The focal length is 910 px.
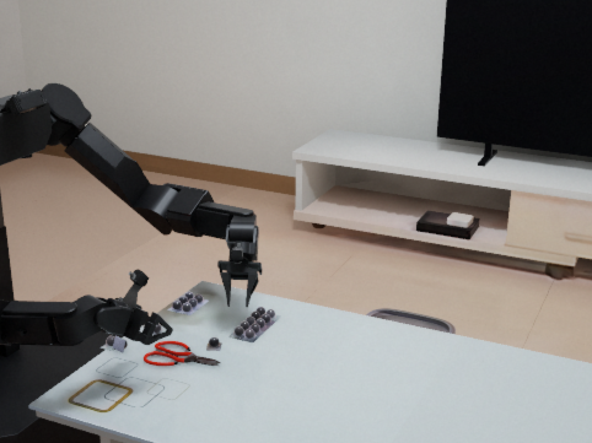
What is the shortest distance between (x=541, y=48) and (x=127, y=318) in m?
2.272

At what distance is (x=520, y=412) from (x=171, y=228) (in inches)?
39.31

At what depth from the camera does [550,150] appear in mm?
3619

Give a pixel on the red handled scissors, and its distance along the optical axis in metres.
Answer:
(211, 361), 2.023 metres

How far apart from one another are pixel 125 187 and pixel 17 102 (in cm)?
40.6

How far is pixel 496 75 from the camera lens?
3.617 metres

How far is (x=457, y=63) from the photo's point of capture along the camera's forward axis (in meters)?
3.670

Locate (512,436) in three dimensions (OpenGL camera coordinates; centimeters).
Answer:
(42.6, -42.2, -177.3)

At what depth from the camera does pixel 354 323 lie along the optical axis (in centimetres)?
222.0

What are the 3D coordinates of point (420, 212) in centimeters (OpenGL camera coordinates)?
(53.6, 3.7, -390.3)

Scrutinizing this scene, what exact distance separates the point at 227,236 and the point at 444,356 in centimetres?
58.0

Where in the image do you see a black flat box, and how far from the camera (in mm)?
(436, 219), 3723 mm

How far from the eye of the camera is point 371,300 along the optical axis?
3.315 metres

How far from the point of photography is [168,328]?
193.1 cm

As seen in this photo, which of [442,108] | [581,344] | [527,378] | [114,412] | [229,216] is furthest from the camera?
[442,108]

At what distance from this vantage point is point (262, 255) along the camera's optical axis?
3.691m

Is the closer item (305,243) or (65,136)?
(65,136)

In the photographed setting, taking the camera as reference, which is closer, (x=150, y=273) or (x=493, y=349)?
(x=493, y=349)

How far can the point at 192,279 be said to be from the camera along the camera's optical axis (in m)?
3.468
